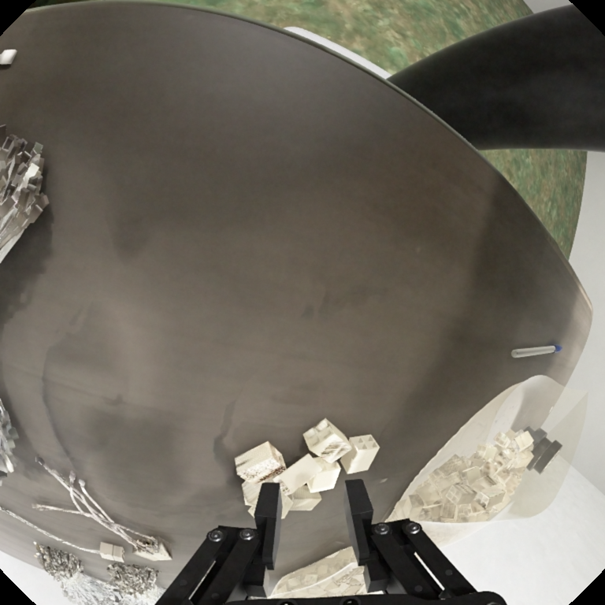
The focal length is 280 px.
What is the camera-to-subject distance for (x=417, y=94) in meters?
0.220

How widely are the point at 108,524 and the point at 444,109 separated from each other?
47.8 cm

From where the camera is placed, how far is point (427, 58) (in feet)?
0.641

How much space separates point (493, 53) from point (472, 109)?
2.46 inches

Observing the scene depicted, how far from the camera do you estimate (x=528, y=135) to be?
0.150 metres

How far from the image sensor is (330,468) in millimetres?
163

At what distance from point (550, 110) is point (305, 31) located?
640 mm

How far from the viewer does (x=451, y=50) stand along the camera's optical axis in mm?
159

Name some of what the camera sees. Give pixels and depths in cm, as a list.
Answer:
- finished connector (155,547): 15.1 cm
- loose cream connector block (332,447): 14.7 cm

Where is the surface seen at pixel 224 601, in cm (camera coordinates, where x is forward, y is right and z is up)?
(3.9, -2.0, -7.7)

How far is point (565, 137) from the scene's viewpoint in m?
0.119

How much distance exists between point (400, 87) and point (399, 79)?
0.015m

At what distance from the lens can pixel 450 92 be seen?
0.594ft

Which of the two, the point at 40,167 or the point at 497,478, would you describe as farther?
the point at 497,478

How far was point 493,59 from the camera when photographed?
0.121 meters

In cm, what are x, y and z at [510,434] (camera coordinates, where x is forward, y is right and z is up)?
(27.6, 28.4, -18.1)

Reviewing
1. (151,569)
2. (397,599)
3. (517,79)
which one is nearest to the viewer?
(397,599)

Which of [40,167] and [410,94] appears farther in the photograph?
[410,94]
